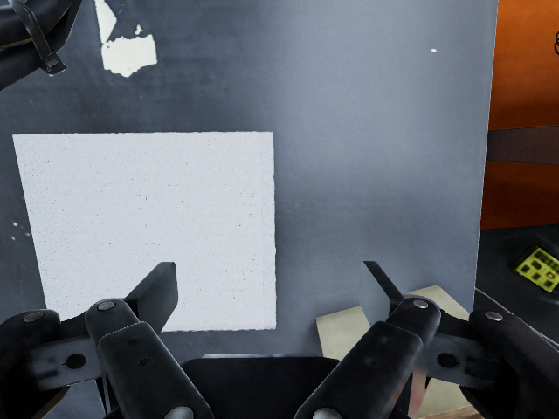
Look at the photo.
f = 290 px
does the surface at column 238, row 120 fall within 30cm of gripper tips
yep

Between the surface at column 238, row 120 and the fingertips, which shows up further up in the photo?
the surface at column 238, row 120

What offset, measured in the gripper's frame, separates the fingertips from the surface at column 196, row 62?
left: 7.2cm, then up: 13.9cm, then forward: 15.6cm

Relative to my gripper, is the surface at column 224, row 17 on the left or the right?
left

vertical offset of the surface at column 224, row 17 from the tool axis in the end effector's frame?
up: 17.6cm

